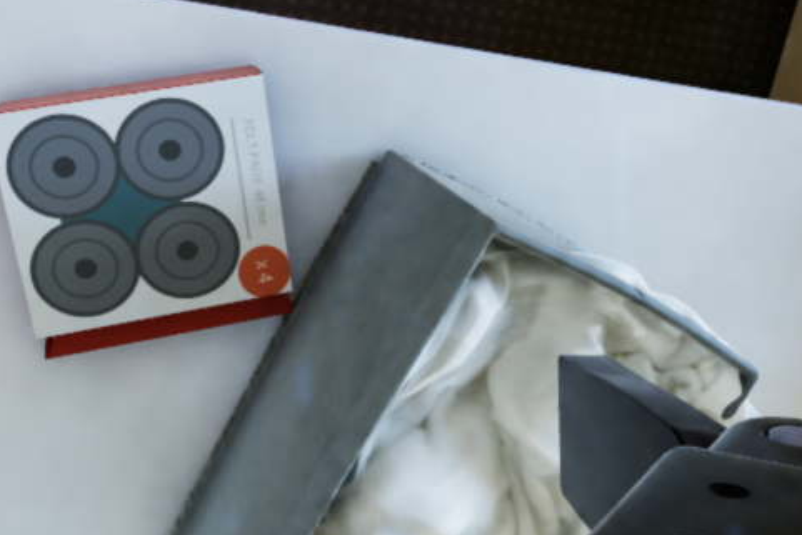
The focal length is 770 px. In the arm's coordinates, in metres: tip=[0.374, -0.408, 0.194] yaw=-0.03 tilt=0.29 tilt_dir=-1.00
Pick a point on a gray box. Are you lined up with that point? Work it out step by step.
Gray box: at (357, 290)
Where the gripper would land: (198, 136)
Offset right in the image ~ 0.069 m
Offset up in the image ~ -0.069 m
Image right, in the arm's axes = (cos(yaw), sin(yaw)) = (cos(-0.03), sin(-0.03)) = (1.000, -0.030)
Image up, in the arm's axes = (-sin(yaw), cos(yaw)) = (0.030, 1.000)
Move = offset right * image right + offset up * image up = 0.069 * (1.000, -0.030) + (-0.069) * (0.030, 1.000) = (0.067, -0.071) m
Goal = tip + move = (0.374, -0.408) + (0.067, -0.071) = (0.441, -0.479) m
Length of the move = sqrt(0.067**2 + (-0.071)**2) = 0.098 m
Lined up (within 0.02 m)? 0.098 >= 0.02, so no
